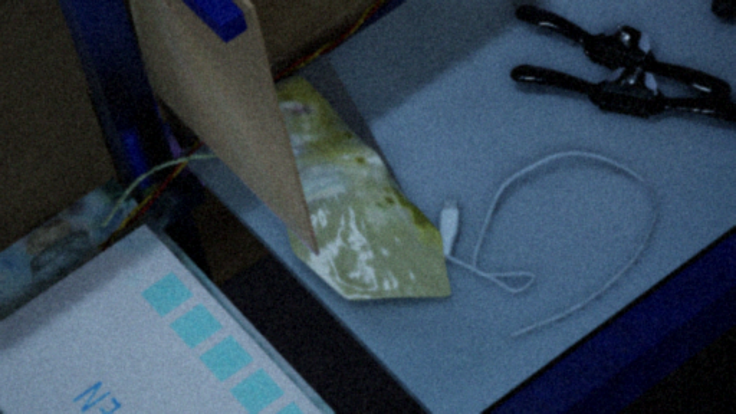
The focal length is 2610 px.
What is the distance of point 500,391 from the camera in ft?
6.734

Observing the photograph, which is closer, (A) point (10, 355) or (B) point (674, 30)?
(A) point (10, 355)

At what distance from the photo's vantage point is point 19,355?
2.111 metres

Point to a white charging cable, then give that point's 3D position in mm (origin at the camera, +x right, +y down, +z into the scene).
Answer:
[446, 223], at (65, 14, 2147)

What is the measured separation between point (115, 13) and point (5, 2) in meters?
0.090

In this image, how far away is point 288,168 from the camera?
196.7 centimetres

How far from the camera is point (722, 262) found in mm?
2103

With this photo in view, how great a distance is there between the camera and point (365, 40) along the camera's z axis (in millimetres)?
2291

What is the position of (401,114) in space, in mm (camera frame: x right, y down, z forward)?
(29, -80, 2236)

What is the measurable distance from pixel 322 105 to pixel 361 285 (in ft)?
0.639

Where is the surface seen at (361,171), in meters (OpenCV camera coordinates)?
(-0.005, -0.029, 2.173)

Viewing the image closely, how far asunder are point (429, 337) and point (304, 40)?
13.10 inches

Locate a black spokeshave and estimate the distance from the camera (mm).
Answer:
[617,95], 2200 mm

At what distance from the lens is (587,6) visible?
7.477 feet

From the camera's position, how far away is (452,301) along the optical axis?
211.1 cm

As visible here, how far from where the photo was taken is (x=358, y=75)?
2.269m

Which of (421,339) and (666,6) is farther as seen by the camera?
(666,6)

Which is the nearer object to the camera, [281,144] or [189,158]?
[281,144]

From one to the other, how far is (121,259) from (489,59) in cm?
36.8
